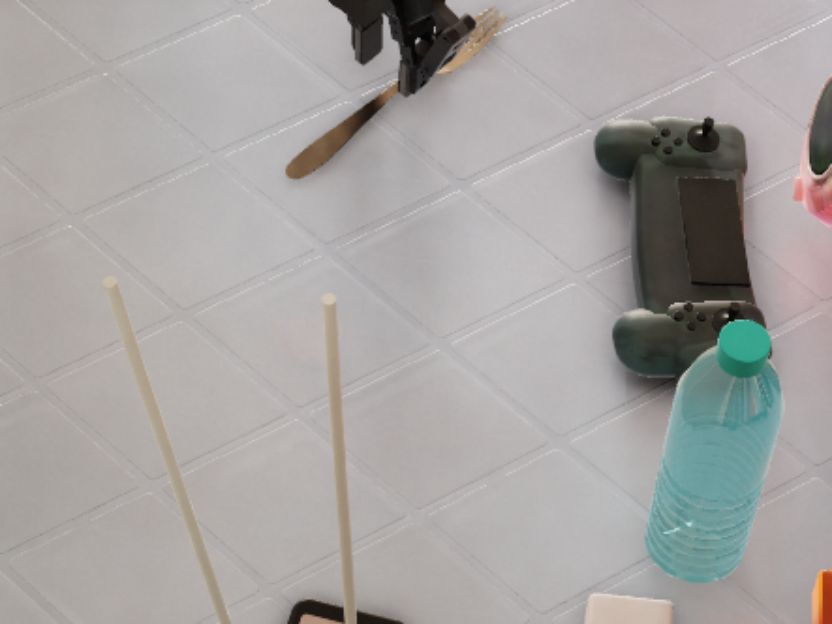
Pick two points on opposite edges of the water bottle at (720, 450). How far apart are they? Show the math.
Physical size: about 6.7 cm
Opposite edges: (665, 437), (769, 463)
Size in pixels = sqrt((769 - 665)^2 + (463 - 437)^2) = 107 px
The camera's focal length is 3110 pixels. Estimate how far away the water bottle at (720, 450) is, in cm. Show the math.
Depth = focal length * physical size / size in pixels = 3110 * 6.7 / 107 = 194.7 cm
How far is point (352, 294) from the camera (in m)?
2.145
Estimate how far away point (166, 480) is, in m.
2.045
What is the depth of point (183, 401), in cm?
208.1
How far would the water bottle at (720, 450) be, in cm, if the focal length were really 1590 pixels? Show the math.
Depth = focal length * physical size / size in pixels = 1590 * 6.7 / 107 = 99.6 cm
